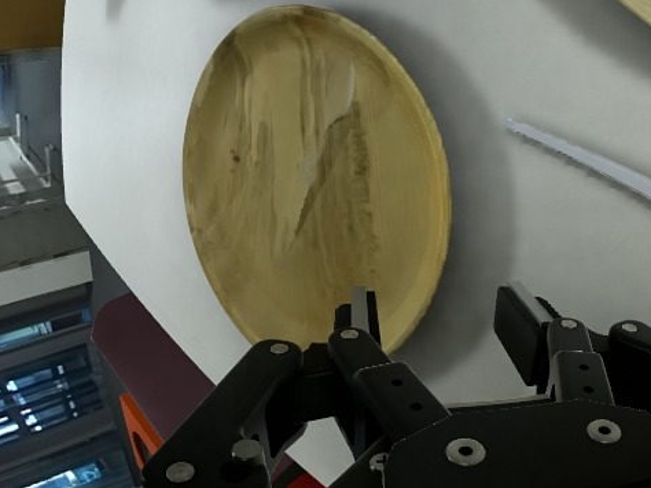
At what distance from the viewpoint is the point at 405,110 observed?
0.226 meters

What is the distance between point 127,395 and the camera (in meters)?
1.192

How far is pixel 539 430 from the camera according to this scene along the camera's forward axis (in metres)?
0.067

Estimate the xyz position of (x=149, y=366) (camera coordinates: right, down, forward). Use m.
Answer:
(-0.301, 0.210, 0.715)

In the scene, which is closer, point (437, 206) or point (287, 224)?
point (437, 206)

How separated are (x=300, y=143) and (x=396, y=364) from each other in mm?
220

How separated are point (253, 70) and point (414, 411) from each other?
28.9cm

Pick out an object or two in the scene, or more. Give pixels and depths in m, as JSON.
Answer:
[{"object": "brown plate", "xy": [335, 125], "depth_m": 0.268}]

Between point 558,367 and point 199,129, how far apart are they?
1.123ft

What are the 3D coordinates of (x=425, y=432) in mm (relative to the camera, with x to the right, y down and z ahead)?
(16, 32, 71)

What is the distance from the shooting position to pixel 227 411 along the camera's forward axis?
90mm

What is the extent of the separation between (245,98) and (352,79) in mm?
109

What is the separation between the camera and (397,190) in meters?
0.246

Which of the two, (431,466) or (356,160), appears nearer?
(431,466)

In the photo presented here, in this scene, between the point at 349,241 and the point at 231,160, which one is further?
the point at 231,160

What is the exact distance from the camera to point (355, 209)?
0.894 feet

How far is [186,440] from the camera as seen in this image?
8.0 centimetres

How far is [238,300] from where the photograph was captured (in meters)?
0.374
